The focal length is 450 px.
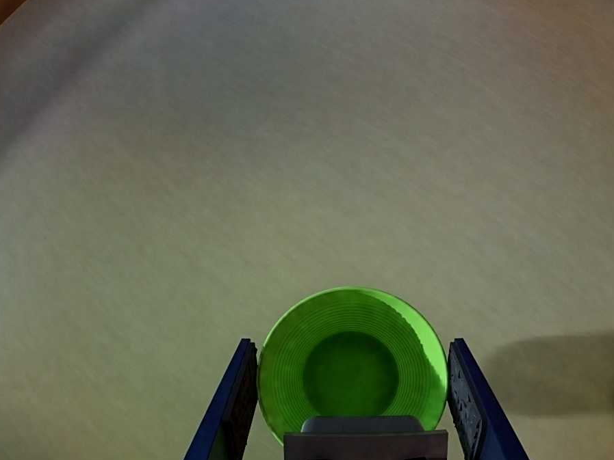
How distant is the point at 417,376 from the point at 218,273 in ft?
0.530

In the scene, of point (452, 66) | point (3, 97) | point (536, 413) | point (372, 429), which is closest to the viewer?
point (372, 429)

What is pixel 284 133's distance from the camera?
0.338m

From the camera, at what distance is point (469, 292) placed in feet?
0.949

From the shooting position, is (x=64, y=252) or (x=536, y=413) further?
(x=64, y=252)

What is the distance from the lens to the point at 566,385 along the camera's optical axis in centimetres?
26.2

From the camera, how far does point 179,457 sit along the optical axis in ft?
0.889

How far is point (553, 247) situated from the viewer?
0.293 metres

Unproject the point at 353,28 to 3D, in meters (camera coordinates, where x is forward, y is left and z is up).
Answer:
(0.367, -0.039, 0.178)

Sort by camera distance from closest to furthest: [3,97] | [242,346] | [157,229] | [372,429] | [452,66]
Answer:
[372,429]
[242,346]
[157,229]
[452,66]
[3,97]

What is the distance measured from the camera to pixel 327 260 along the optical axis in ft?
1.000

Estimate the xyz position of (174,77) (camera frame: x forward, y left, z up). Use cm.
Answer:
(36.5, 11.8, 13.2)

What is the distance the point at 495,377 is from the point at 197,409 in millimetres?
201

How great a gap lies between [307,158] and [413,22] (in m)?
0.168

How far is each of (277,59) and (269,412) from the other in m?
0.290

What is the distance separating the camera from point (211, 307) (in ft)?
0.989

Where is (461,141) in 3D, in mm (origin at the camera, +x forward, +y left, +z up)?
(324, -118, 68)

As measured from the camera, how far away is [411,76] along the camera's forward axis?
346mm

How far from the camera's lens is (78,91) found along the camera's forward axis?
14.68 inches

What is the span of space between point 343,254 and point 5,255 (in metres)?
0.288

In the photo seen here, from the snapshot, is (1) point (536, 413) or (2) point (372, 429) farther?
(1) point (536, 413)

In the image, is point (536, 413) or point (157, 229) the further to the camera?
point (157, 229)

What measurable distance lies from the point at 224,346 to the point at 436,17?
1.086 ft
